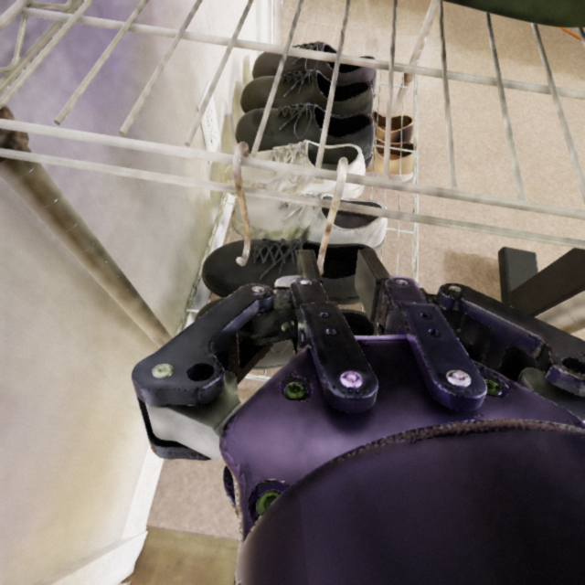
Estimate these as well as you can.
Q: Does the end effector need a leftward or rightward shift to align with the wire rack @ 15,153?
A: left
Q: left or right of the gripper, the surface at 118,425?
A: left
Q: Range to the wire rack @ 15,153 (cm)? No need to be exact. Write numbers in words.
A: seventeen centimetres
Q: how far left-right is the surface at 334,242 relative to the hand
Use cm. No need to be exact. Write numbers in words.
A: right: seven centimetres
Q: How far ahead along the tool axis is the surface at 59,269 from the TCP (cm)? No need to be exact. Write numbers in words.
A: twelve centimetres
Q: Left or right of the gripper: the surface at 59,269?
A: left
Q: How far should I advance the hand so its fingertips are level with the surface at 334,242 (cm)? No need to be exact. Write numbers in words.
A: forty-two centimetres
